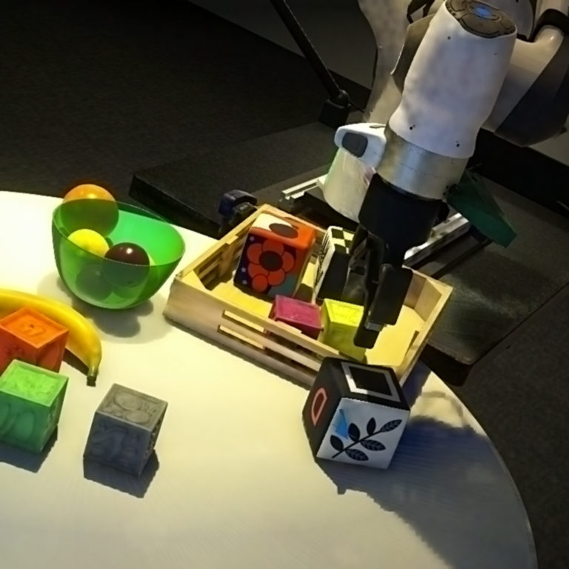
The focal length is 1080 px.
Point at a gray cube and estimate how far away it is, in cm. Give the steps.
Location: (124, 430)
Edge pixels: (111, 468), (138, 391)
Apparent size = sqrt((138 - 111)^2 + (468 - 391)^2) = 82 px
Physical size: about 7.5 cm
Distance = focal length * physical size / apparent size = 1080 * 7.5 / 82 = 98.8 cm
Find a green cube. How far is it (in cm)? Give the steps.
Location: (30, 401)
Edge pixels: (14, 445), (39, 367)
Apparent size = sqrt((39 - 14)^2 + (445 - 367)^2) = 82 px
Physical size: about 7.4 cm
Distance = focal length * physical size / apparent size = 1080 * 7.4 / 82 = 97.5 cm
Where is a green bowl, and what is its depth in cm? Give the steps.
Location: (76, 270)
Edge pixels: (54, 253), (183, 253)
Apparent size = 183 - 54 = 129 px
Physical size: about 14.7 cm
Distance = focal length * physical size / apparent size = 1080 * 14.7 / 129 = 123.1 cm
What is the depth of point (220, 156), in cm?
183.9
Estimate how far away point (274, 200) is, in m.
1.71
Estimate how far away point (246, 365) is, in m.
1.22
